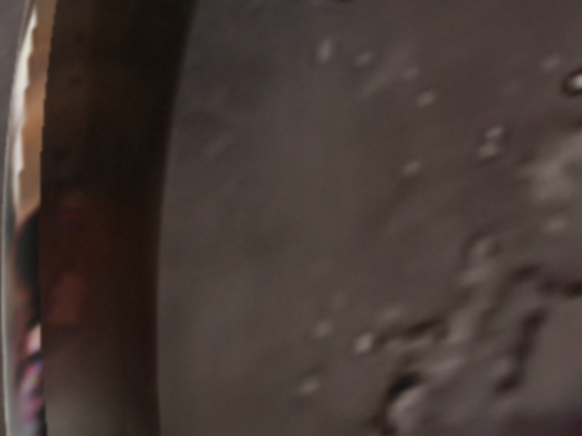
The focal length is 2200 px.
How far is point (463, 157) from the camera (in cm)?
34.1
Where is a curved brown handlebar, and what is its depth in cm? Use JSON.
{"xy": [74, 236], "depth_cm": 30.7}
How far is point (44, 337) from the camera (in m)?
0.29
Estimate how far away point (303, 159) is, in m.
0.36
